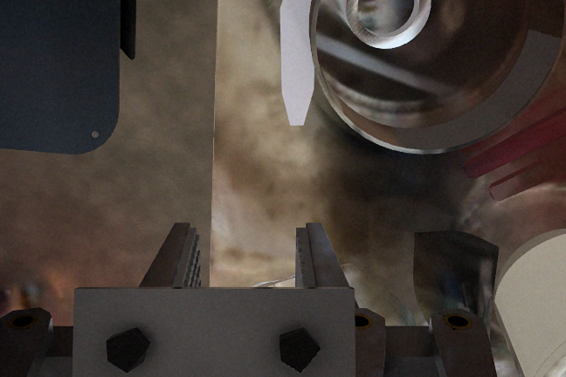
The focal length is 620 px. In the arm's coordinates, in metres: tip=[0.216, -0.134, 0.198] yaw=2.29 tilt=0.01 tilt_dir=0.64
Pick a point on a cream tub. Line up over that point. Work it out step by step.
Cream tub: pixel (536, 325)
Where the gripper would land: (256, 110)
Error right in the image ≈ 0.158 m
Error up in the image ≈ -0.105 m
Image right, in the arm's axes = (cos(yaw), sin(yaw)) = (cos(2.29), sin(2.29)) = (-0.659, 0.752)
Image up, in the arm's axes = (-sin(yaw), cos(yaw)) = (-0.752, -0.659)
Move = error right × image right + error up × image up = 0.158 × (-0.659, 0.752) + (-0.105) × (-0.752, -0.659) = (-0.025, 0.188) m
New position = tip + move = (0.216, -0.134) + (-0.025, 0.188) = (0.191, 0.054) m
Distance to move = √((-0.025)² + 0.188²) = 0.190 m
Already lined up (within 0.02 m)? 0.190 ≥ 0.02, so no
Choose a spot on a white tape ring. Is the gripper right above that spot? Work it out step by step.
White tape ring: pixel (406, 29)
Where the gripper would land: (256, 110)
Error right in the image ≈ 0.080 m
Error up in the image ≈ 0.052 m
Image right, in the arm's axes = (cos(yaw), sin(yaw)) = (cos(2.29), sin(2.29)) = (-0.659, 0.752)
Image up, in the arm's axes = (-sin(yaw), cos(yaw)) = (-0.752, -0.659)
Move = error right × image right + error up × image up = 0.080 × (-0.659, 0.752) + 0.052 × (-0.752, -0.659) = (-0.092, 0.026) m
New position = tip + move = (0.216, -0.134) + (-0.092, 0.026) = (0.124, -0.108) m
Distance to move = √((-0.092)² + 0.026²) = 0.096 m
Lined up (within 0.02 m)? 0.096 ≥ 0.02, so no
